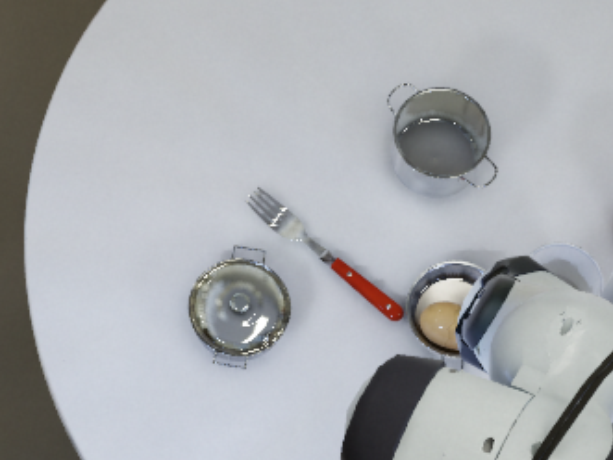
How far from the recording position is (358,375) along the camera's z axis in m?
2.50

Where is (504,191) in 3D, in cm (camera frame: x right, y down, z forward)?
(19.9, -3.8, 257.8)

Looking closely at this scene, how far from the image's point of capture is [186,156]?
2570 millimetres

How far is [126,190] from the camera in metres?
2.55

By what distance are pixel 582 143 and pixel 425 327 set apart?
26.8 centimetres

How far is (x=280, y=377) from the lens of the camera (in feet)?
8.20

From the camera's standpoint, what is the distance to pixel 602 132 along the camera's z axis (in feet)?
8.55

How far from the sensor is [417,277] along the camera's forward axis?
251.2cm

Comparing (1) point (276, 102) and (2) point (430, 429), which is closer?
(2) point (430, 429)

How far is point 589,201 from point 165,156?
0.43 m

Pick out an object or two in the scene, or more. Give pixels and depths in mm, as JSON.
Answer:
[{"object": "silver lid", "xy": [247, 308], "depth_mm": 2462}, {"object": "brown egg", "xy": [434, 325], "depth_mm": 2483}, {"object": "silver pot", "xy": [452, 121], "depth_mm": 2598}, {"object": "fork", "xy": [389, 306], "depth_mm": 2515}]

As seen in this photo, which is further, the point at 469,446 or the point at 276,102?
the point at 276,102

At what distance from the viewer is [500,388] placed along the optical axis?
1716 mm

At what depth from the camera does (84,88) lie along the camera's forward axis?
2588 mm

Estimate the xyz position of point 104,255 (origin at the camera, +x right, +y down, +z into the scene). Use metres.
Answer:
(-0.200, 0.025, 2.529)

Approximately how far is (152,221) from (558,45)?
459 mm

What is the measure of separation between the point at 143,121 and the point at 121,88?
4.3 centimetres
